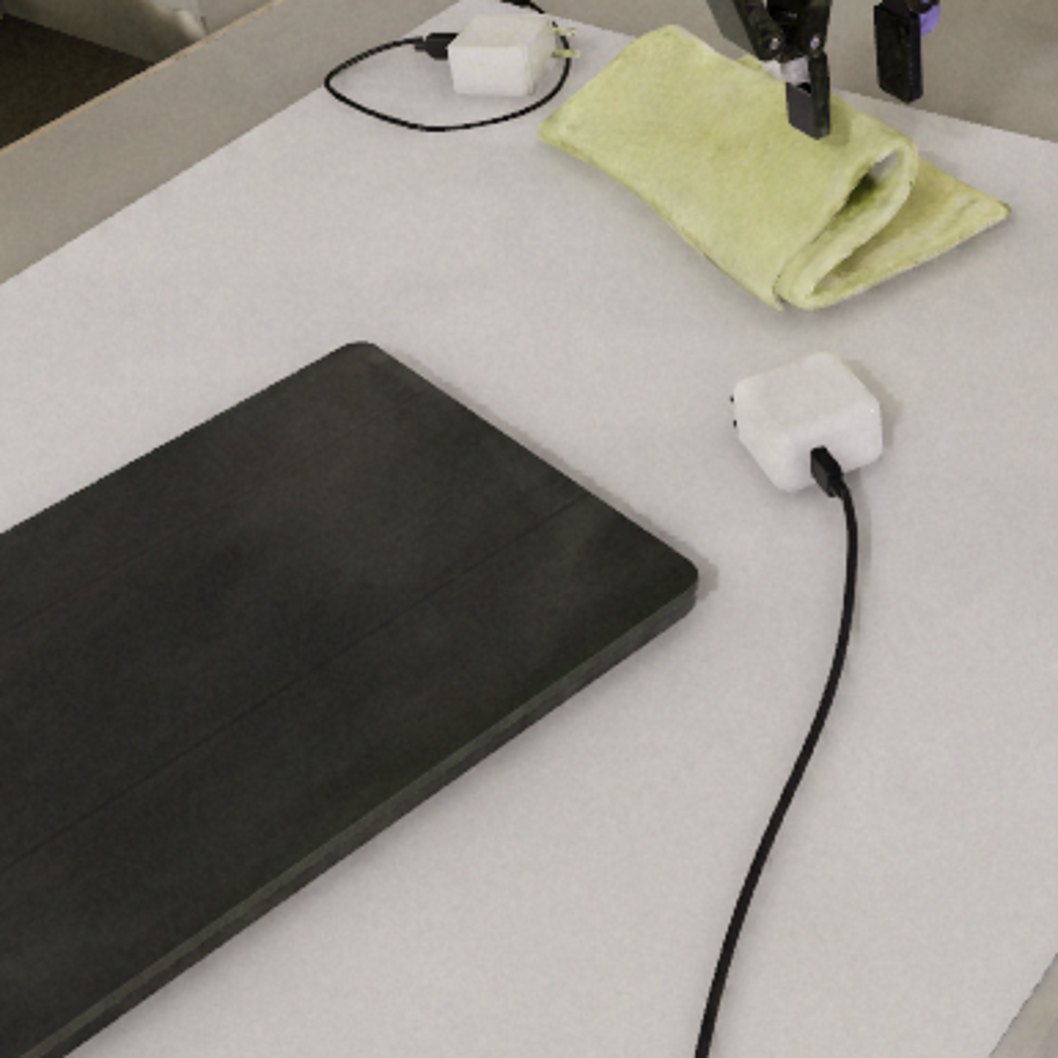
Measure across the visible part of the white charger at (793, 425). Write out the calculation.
Physical size ≈ 5.2 cm
Endpoints: (745, 443), (873, 397)
Size in pixels = sqrt((873 - 745)^2 + (443 - 397)^2) = 136 px
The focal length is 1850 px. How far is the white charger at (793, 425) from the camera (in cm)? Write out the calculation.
Depth = focal length * physical size / size in pixels = 1850 * 5.2 / 136 = 70.7 cm
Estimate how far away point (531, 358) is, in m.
0.772
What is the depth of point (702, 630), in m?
0.636
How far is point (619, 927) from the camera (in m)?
0.543
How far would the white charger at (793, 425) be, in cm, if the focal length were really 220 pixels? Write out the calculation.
Depth = focal length * physical size / size in pixels = 220 * 5.2 / 136 = 8.4 cm
